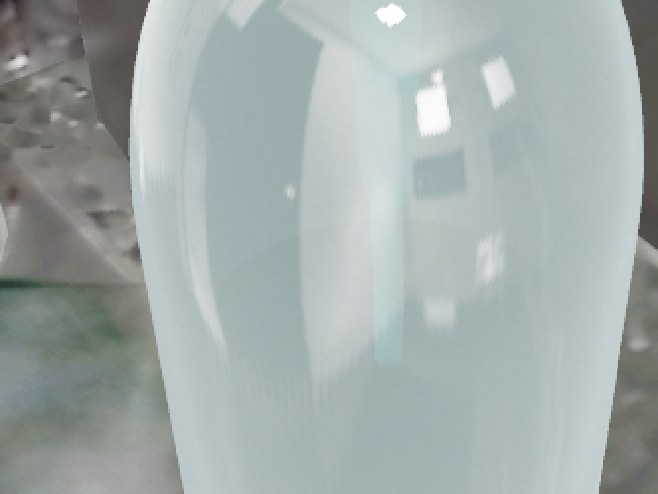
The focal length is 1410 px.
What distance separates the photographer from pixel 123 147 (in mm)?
362

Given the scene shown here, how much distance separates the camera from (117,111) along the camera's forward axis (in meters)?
0.35

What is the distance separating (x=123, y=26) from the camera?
321 millimetres

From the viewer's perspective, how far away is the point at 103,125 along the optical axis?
1.222 feet

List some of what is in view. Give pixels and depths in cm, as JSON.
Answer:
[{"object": "soap dispenser bottle", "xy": [374, 242], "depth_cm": 17.8}]
